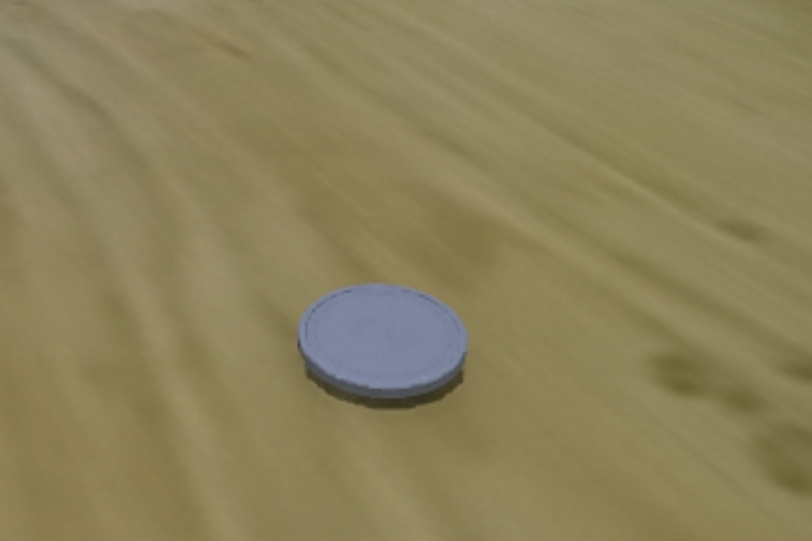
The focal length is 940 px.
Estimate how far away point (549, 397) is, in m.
0.105
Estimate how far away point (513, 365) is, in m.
0.109
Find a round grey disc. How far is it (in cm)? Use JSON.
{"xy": [412, 347], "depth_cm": 10.7}
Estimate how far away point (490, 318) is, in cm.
11.6
